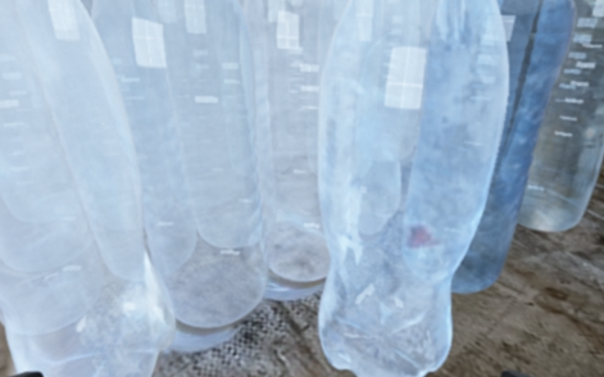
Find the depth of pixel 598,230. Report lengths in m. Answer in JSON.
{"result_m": 0.286}
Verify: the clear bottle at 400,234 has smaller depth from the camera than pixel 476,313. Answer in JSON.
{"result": true}
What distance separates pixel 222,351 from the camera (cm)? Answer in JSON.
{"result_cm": 21.2}
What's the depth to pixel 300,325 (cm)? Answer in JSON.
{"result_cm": 22.5}
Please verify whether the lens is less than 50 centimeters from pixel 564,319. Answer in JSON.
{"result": true}
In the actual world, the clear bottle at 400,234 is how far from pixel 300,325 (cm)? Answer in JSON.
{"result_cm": 11.9}
